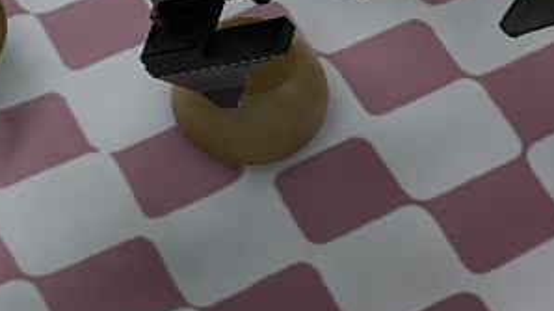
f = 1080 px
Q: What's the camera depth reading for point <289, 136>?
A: 76.5 centimetres.
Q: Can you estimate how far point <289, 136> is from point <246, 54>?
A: 15.1 centimetres.
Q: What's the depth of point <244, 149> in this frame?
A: 76.3 centimetres.
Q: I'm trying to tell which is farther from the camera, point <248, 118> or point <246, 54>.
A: Point <248, 118>.
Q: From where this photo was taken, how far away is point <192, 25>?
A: 65.7 centimetres.
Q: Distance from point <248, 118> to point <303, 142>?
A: 5.3 centimetres.
